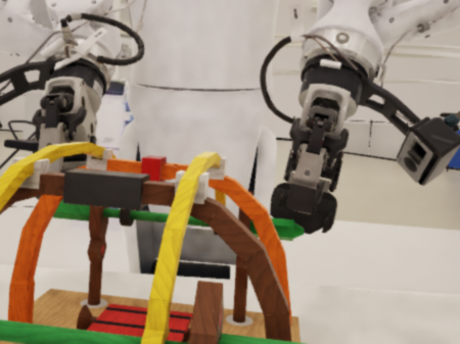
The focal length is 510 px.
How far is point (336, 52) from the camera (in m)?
0.485
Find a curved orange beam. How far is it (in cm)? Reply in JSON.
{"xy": [44, 208], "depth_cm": 38.6}
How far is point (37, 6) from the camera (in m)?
0.626
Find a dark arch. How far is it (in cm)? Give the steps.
Location: (250, 253)
Edges: (198, 183), (291, 333)
Span in the image = √((291 - 198)² + (333 - 183)²) = 176 px
Physical span ≈ 9.0 cm
Depth = focal length × physical span / span in the image = 510 × 9.0 / 176 = 26.1 cm
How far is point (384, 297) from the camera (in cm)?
61.8
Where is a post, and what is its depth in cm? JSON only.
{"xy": [100, 223], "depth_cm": 44.8}
